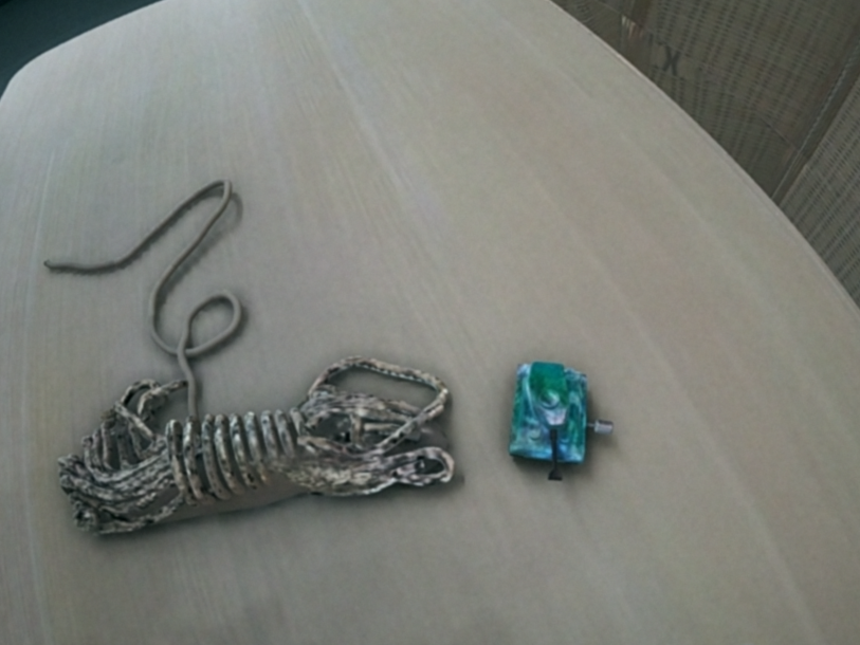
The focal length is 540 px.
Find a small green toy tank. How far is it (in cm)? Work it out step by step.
Location: (541, 393)
Edges: (513, 417), (613, 428)
Size in the image = sqrt((613 - 513)^2 + (428 - 417)^2) = 101 px
Actual size: about 4.8 cm
Distance = focal length * actual size / size in the image = 540 * 4.8 / 101 = 25.7 cm
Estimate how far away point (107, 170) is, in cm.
35.3
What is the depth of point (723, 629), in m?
0.216
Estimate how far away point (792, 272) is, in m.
0.325
